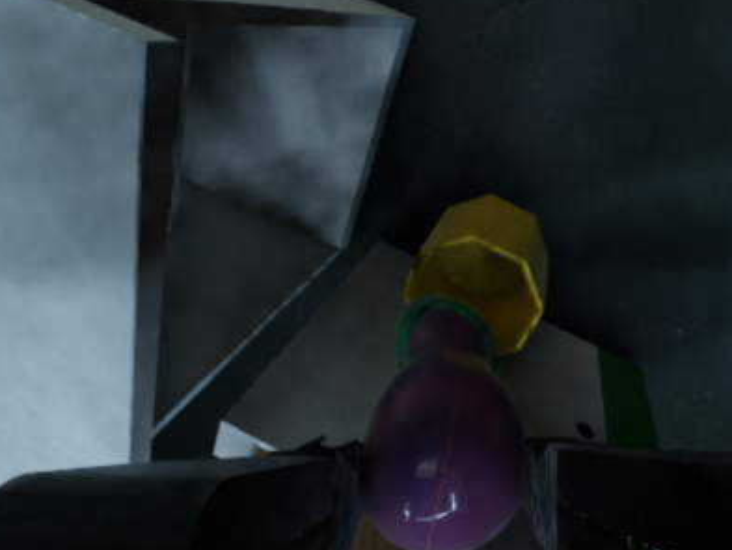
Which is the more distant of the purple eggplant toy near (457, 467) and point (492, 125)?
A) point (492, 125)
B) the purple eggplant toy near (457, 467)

A) point (492, 125)

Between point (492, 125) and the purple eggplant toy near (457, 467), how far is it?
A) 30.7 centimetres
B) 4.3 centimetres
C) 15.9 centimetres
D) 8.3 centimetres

C) 15.9 centimetres

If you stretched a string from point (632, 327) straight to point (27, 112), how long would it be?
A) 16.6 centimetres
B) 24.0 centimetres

B) 24.0 centimetres

